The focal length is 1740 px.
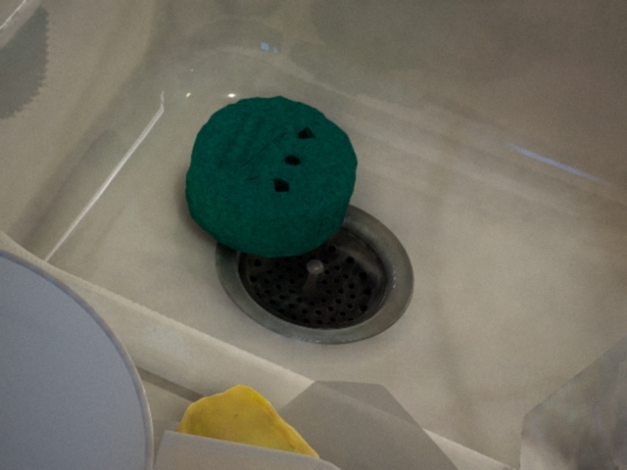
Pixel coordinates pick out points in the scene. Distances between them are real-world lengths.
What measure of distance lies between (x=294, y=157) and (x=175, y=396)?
13.73 inches

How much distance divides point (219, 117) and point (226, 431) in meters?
0.406

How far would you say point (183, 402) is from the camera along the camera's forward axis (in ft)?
2.226

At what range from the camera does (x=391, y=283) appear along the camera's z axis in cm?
101.1

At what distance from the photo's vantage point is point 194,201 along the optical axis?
100.3 cm

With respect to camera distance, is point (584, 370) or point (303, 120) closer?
point (584, 370)

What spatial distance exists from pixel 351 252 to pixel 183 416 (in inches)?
15.45

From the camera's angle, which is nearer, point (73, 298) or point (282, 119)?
point (73, 298)

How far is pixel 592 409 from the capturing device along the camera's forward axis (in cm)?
67.6

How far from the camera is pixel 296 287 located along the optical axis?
3.350ft

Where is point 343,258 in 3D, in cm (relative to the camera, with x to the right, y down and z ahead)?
(1.8, 1.4, 103.9)

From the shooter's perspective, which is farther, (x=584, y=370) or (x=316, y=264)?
(x=316, y=264)

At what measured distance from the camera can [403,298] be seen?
0.999 meters

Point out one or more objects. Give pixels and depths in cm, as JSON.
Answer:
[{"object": "green scrubber", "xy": [254, 201], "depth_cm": 97.9}]

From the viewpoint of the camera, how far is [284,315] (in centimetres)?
100.6

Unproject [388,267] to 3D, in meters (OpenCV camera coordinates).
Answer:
(0.044, 0.019, 1.019)

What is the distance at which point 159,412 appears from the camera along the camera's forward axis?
0.674 m
